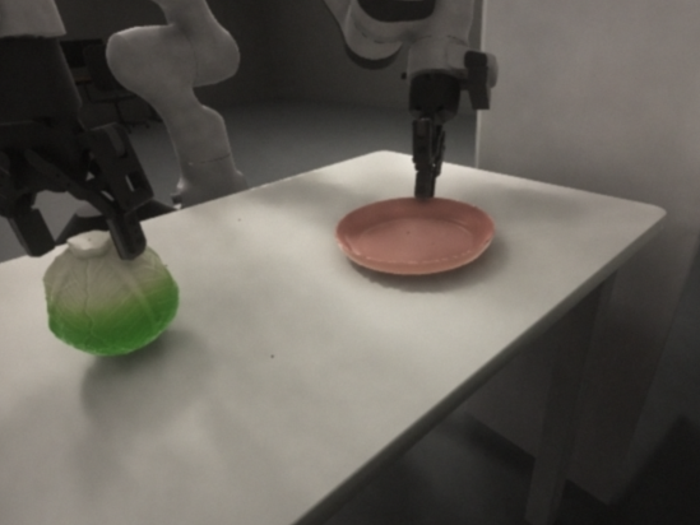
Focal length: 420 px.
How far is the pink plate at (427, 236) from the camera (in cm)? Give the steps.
Actual size ≈ 19.6 cm
Edge pixels: (335, 235), (493, 235)
Apparent size = 493 - 335 = 158 px
Depth = focal length × actual size / apparent size = 420 × 19.6 / 158 = 52.1 cm
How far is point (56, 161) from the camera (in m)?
0.298
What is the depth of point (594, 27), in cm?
62.5
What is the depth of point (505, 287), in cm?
44.4
